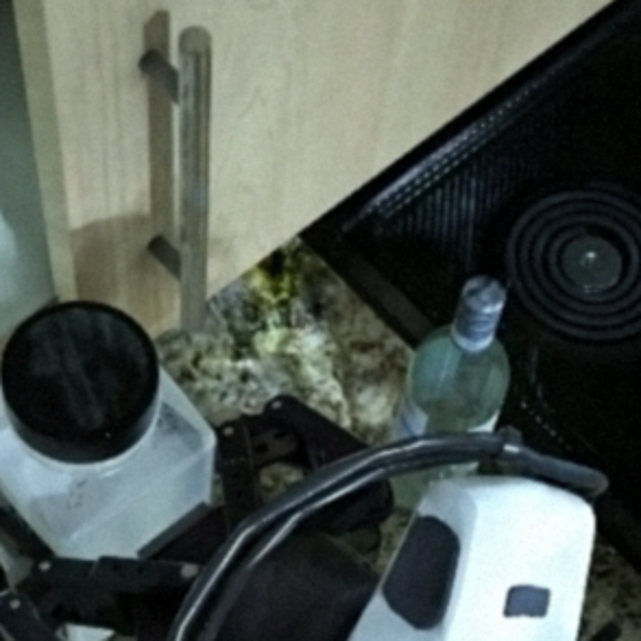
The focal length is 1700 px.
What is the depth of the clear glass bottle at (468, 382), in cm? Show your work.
Actual size ~ 7.4 cm
Opposite edges: (407, 368), (505, 392)
Apparent size = sqrt((505 - 407)**2 + (392 - 368)**2) = 101 px
Distance from the camera = focal length * actual size / apparent size = 1700 * 7.4 / 101 = 124.6 cm
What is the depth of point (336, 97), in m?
0.770
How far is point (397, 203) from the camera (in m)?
1.487
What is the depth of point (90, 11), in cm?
58.6
